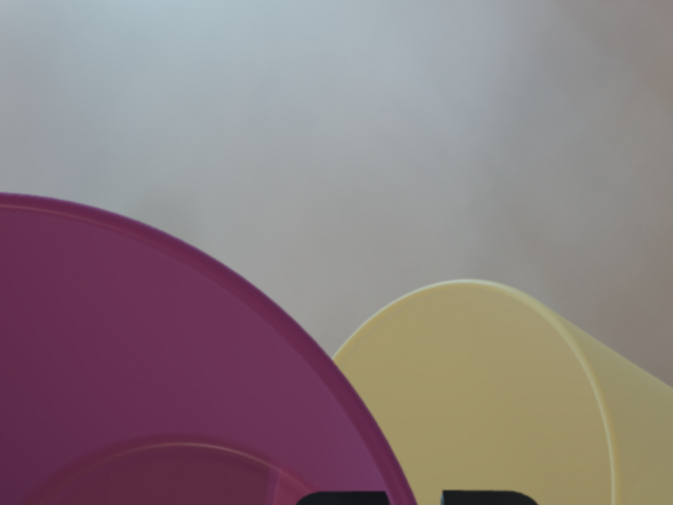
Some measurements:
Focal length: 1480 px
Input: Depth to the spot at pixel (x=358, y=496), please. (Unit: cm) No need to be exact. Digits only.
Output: 12
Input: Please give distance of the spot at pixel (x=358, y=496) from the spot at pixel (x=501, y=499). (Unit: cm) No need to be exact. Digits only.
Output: 1
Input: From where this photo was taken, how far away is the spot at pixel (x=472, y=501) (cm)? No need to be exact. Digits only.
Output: 12
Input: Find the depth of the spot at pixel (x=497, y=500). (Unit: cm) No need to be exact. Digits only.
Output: 12
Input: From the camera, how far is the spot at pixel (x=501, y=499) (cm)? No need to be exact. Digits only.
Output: 12
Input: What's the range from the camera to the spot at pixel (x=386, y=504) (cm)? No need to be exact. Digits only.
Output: 12
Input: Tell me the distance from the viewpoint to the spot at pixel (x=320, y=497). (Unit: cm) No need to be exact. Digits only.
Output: 12
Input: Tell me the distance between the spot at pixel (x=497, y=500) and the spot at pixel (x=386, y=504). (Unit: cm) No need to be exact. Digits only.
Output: 1
